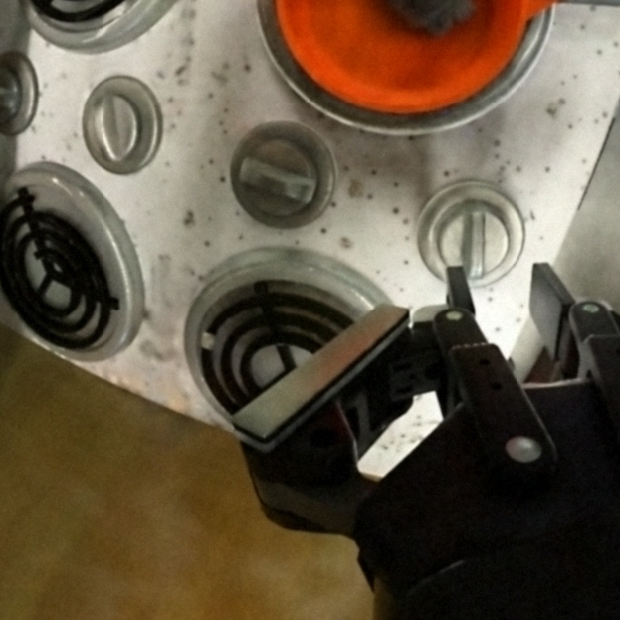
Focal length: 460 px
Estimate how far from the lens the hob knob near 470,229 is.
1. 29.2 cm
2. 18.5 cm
2

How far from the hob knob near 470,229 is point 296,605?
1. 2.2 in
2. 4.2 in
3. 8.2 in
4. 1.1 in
3

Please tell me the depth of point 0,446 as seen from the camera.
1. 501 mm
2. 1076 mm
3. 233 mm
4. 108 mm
3

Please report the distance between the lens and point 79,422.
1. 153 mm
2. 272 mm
2

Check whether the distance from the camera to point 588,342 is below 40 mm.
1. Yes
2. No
2

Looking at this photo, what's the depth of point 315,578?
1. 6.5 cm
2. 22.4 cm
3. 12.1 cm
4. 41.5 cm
2

